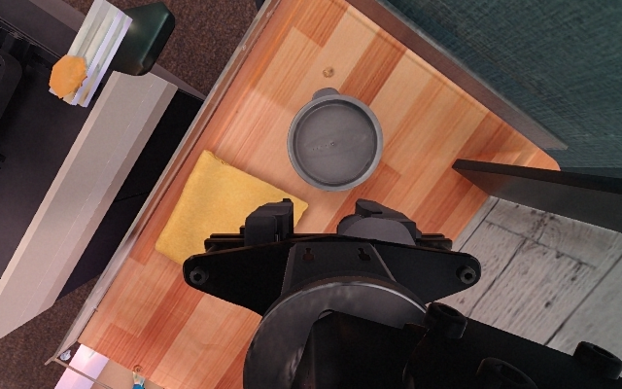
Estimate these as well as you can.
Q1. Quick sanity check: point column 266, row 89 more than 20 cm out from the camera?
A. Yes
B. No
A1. A. Yes

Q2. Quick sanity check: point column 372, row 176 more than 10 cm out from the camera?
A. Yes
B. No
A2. A. Yes

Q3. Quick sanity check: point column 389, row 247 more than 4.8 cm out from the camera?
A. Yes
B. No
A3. A. Yes

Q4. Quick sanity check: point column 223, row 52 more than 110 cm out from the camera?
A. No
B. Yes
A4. A. No

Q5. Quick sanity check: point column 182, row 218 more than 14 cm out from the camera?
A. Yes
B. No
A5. A. Yes

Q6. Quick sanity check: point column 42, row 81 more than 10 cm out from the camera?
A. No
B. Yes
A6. B. Yes

